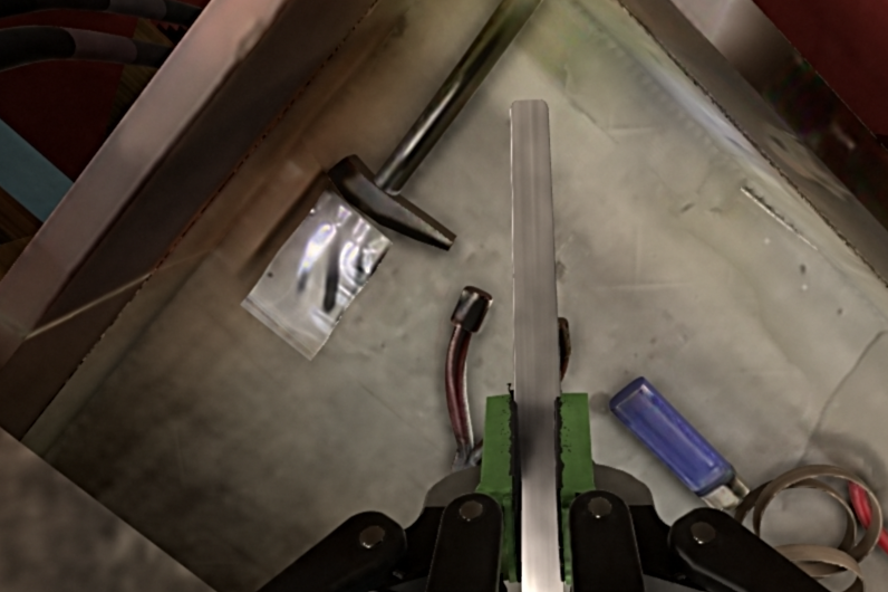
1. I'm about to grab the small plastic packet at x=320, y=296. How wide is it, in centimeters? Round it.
4 cm.
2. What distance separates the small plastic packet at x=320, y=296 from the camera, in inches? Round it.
11 in.
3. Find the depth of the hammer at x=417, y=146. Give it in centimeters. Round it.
25 cm.
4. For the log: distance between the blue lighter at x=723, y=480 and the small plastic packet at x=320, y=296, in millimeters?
220 mm.
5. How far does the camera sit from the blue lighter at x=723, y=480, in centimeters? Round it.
29 cm.
